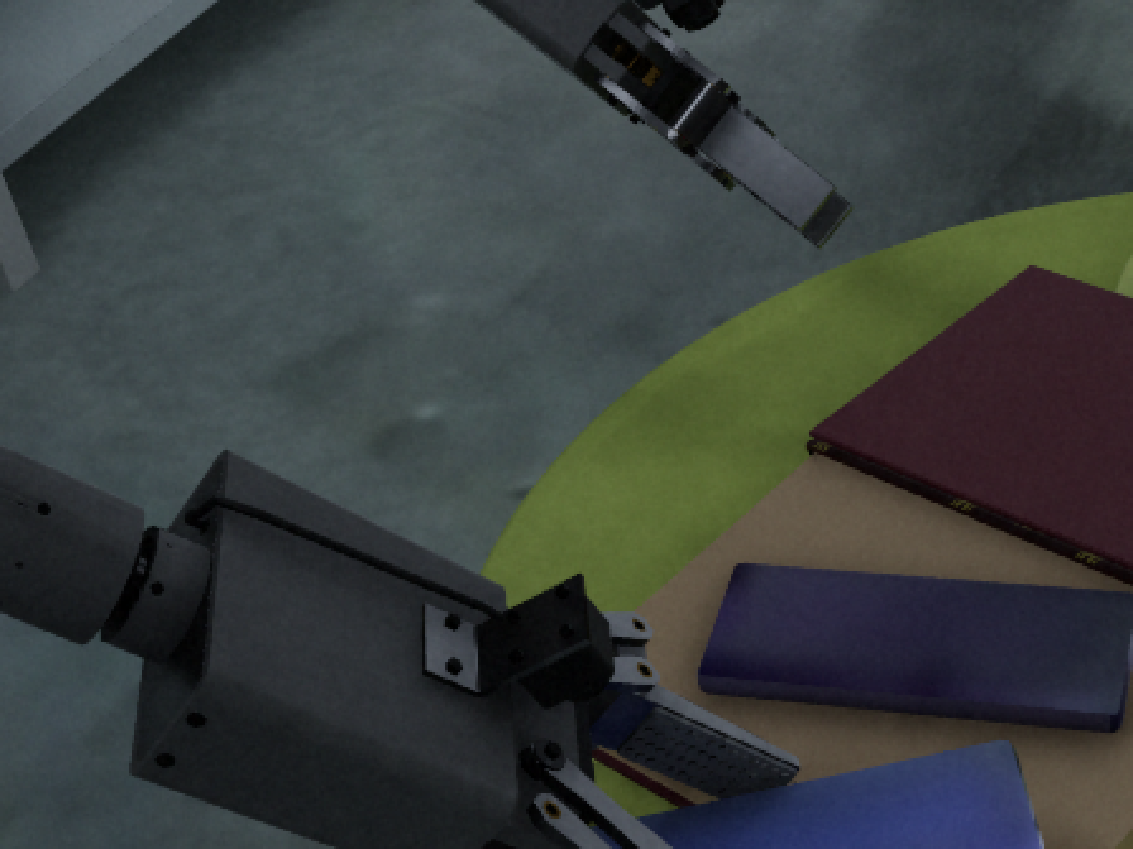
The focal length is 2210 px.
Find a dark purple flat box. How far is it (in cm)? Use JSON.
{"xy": [1055, 645], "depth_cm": 77.8}
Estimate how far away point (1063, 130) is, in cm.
241.0
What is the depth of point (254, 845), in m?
1.847
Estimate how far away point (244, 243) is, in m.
2.566
